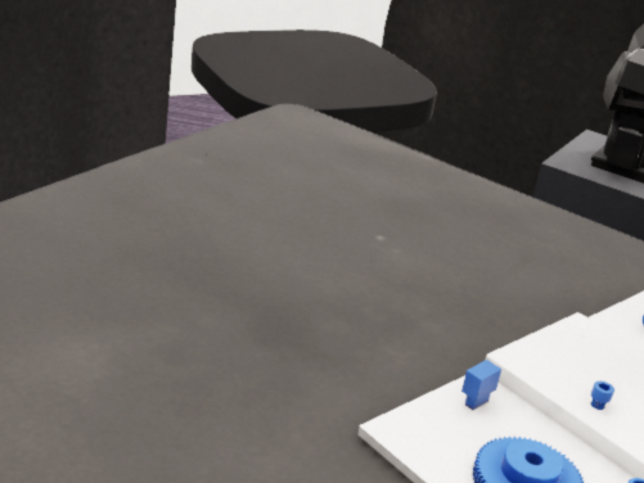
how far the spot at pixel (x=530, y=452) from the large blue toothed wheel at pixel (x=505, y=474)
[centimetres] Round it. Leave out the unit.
2
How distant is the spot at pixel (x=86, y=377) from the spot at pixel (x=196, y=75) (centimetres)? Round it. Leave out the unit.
148
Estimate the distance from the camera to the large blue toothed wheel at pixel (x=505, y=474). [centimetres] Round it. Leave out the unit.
54
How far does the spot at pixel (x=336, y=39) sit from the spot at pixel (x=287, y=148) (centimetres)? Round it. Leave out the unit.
130
